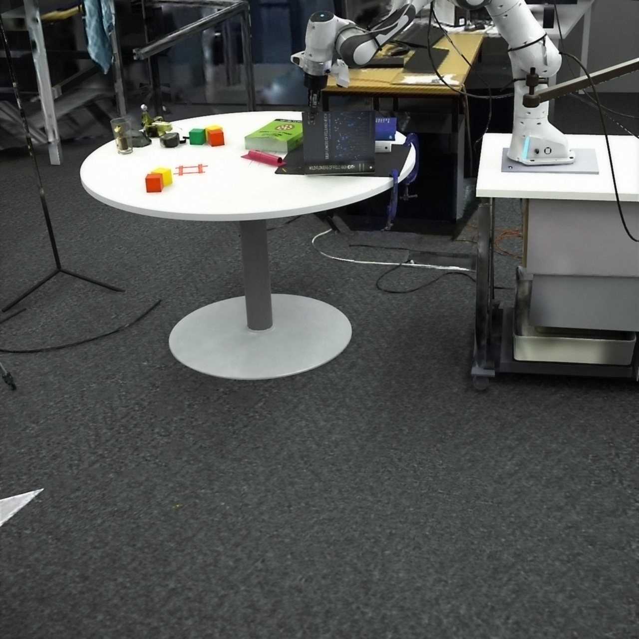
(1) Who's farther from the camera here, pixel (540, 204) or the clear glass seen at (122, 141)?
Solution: The clear glass seen at (122, 141)
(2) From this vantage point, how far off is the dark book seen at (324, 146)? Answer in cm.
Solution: Approximately 333cm
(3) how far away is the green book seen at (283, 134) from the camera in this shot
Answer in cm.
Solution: Approximately 368cm
